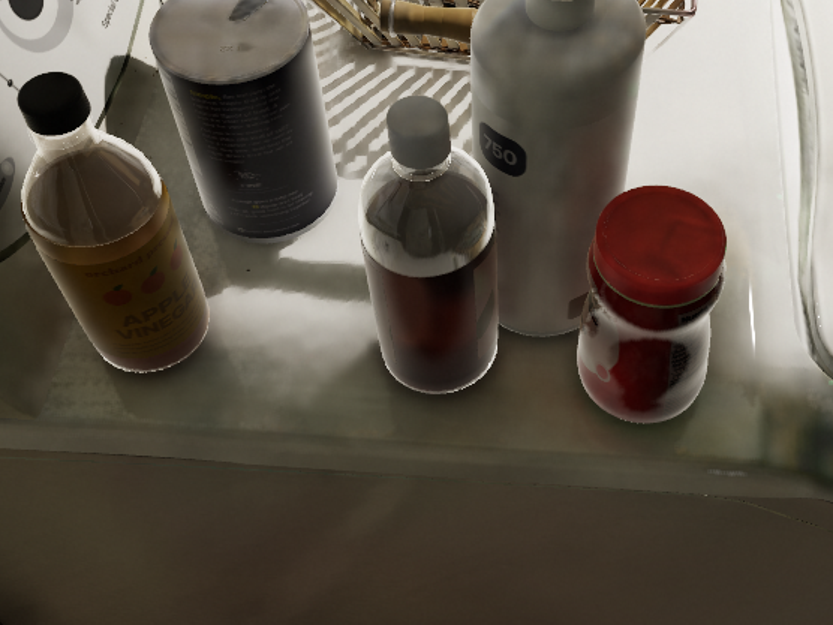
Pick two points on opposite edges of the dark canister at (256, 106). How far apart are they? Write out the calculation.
True size ~ 8.3 cm
Opposite edges: (179, 132), (320, 85)
Size in the image = sqrt((320 - 179)**2 + (132 - 85)**2) = 149 px
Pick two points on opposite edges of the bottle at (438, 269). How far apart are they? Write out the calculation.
True size ~ 6.6 cm
Opposite edges: (367, 277), (497, 264)
Size in the image = sqrt((497 - 367)**2 + (277 - 264)**2) = 131 px
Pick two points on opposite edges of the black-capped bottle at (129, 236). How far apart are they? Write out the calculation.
True size ~ 6.8 cm
Opposite edges: (47, 267), (178, 219)
Size in the image = sqrt((178 - 47)**2 + (267 - 219)**2) = 140 px
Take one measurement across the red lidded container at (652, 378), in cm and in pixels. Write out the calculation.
True size ~ 6.9 cm
Opposite edges: (580, 324), (710, 346)
Size in the image = sqrt((710 - 580)**2 + (346 - 324)**2) = 132 px
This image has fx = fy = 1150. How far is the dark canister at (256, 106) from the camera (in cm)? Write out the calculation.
Distance = focal length * true size / size in the image = 1150 * 8.3 / 149 = 64.1 cm
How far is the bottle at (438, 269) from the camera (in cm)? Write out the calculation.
Distance = focal length * true size / size in the image = 1150 * 6.6 / 131 = 57.9 cm
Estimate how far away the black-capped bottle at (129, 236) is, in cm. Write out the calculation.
Distance = focal length * true size / size in the image = 1150 * 6.8 / 140 = 55.9 cm
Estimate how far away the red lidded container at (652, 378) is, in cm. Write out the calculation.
Distance = focal length * true size / size in the image = 1150 * 6.9 / 132 = 60.1 cm
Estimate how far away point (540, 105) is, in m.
0.520
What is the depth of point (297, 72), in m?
0.622
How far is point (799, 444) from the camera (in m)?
0.642
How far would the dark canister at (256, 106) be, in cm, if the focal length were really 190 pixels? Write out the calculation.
Distance = focal length * true size / size in the image = 190 * 8.3 / 149 = 10.6 cm
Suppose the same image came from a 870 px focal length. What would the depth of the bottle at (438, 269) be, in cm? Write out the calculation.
Distance = focal length * true size / size in the image = 870 * 6.6 / 131 = 43.8 cm
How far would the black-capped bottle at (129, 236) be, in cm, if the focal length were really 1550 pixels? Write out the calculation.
Distance = focal length * true size / size in the image = 1550 * 6.8 / 140 = 75.3 cm
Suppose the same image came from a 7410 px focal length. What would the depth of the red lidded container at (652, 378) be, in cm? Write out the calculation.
Distance = focal length * true size / size in the image = 7410 * 6.9 / 132 = 387.3 cm
